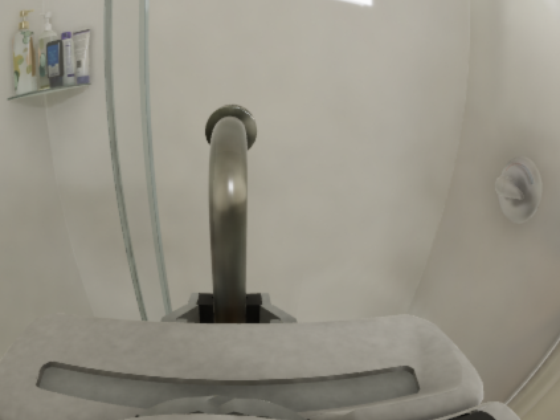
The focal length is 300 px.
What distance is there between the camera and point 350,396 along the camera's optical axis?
0.280 ft

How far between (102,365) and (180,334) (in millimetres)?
36

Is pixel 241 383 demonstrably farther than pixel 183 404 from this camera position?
Yes

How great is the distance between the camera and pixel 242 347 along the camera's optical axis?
106 mm

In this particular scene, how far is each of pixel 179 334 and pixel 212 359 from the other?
0.022 metres

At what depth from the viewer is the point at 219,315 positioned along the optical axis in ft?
0.507

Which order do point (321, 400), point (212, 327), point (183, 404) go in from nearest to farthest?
point (183, 404), point (321, 400), point (212, 327)

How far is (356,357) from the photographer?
0.340ft

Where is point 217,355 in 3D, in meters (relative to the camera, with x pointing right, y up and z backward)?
(-0.022, -0.055, -0.100)

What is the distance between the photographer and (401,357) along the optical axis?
0.103 metres

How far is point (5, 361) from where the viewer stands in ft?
0.226

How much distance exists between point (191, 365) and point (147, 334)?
28 mm

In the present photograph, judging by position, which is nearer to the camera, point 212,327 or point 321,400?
point 321,400

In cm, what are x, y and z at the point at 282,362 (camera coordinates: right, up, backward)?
(0.2, -5.6, -10.0)

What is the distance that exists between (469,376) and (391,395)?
3.0 cm

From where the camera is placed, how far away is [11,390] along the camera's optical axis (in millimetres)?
57

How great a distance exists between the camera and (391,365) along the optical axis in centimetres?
9.8

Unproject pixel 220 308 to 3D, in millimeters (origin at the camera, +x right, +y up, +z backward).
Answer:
(-32, -53, -151)

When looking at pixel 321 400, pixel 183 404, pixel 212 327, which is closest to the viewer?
pixel 183 404

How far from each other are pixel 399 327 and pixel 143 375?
0.110 m

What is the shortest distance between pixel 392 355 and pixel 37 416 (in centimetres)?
13.0

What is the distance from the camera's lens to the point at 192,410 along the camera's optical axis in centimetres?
6.0

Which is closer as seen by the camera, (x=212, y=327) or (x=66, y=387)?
(x=66, y=387)
